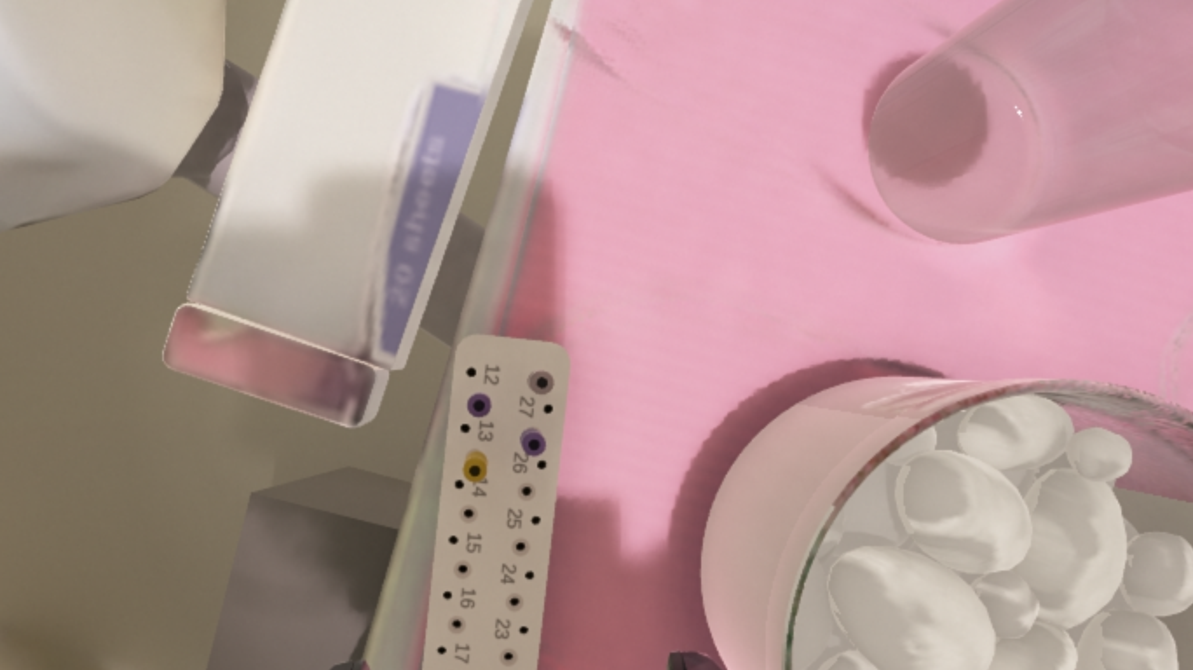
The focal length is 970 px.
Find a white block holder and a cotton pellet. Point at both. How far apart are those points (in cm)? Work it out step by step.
White block holder: pixel (482, 599), depth ≈ 15.8 cm
Cotton pellet: pixel (1036, 419), depth ≈ 14.4 cm
Difference across the image ≈ 8.8 cm
Depth difference = 15.8 − 14.4 = 1.4 cm
Straight-line distance = √(difference across the image² + depth difference²) = √(8.8² + 1.4²) = 8.9 cm
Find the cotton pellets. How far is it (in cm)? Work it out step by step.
Location: (944, 618)
Opposite edges: (871, 662), (951, 570)
Size in the image = √((951 − 871)² + (662 − 570)²) = 122 px
Actual size ≈ 1.8 cm
Distance = focal length × actual size ÷ size in the image = 970 × 1.8 ÷ 122 = 14.3 cm
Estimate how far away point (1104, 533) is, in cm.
14.5
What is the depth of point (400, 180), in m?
0.192
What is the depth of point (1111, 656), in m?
0.148
